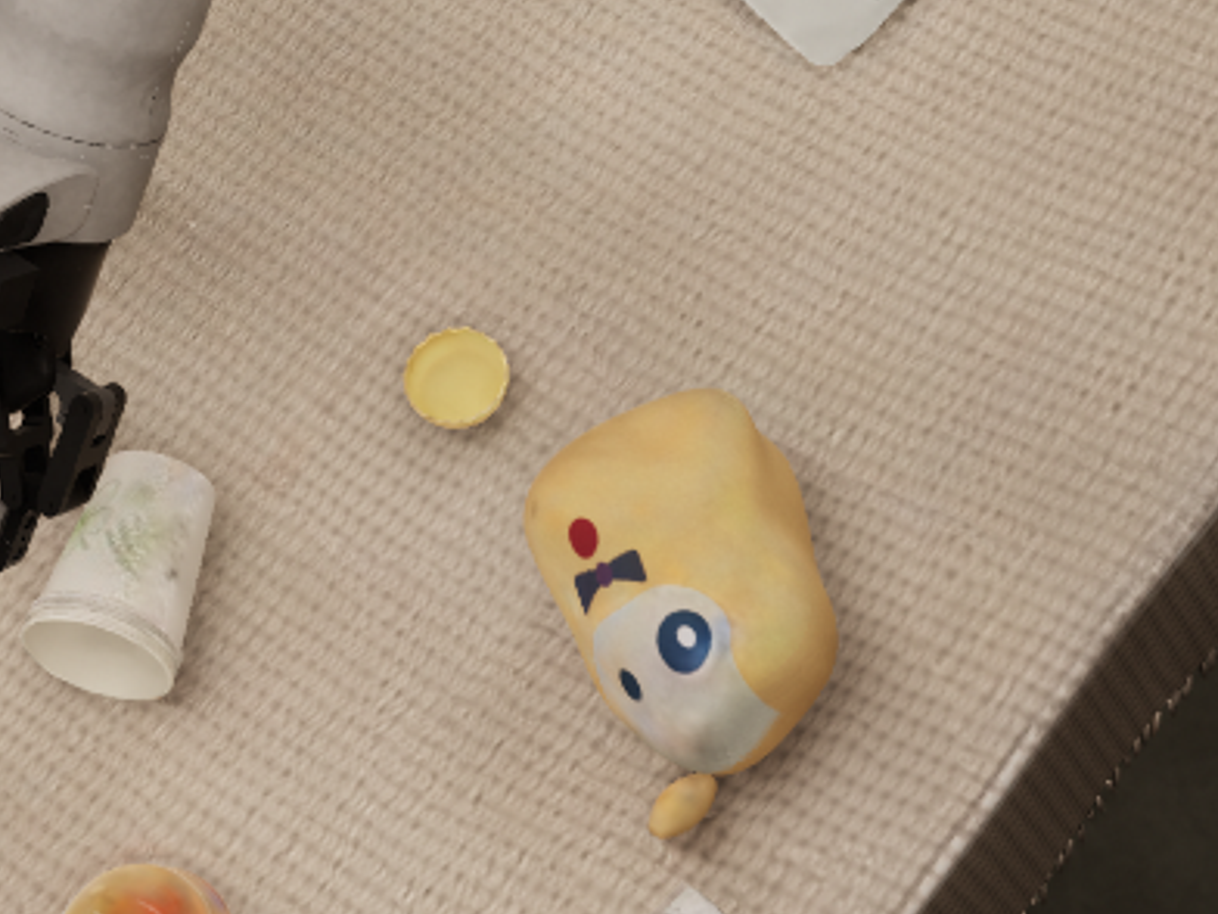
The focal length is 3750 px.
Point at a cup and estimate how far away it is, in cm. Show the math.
Position in the image: (110, 641)
Opposite edges: (21, 628), (173, 678)
Span in the image = sqrt((173 - 21)**2 + (678 - 628)**2) = 160 px
True span ~ 7.0 cm
Depth = focal length * true span / span in the image = 3750 * 7.0 / 160 = 164.1 cm
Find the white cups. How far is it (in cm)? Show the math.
Position in the image: (135, 508)
Opposite edges: (76, 525), (198, 571)
Span in the image = sqrt((198 - 76)**2 + (571 - 525)**2) = 130 px
True span ~ 5.8 cm
Depth = focal length * true span / span in the image = 3750 * 5.8 / 130 = 167.3 cm
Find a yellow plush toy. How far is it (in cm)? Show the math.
Position in the image: (713, 645)
Opposite edges: (620, 413), (765, 754)
Span in the image = sqrt((765 - 620)**2 + (754 - 413)**2) = 371 px
True span ~ 15.7 cm
Depth = focal length * true span / span in the image = 3750 * 15.7 / 371 = 158.7 cm
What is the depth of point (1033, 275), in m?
1.686
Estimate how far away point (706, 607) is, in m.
1.542
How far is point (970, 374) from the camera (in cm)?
166.9
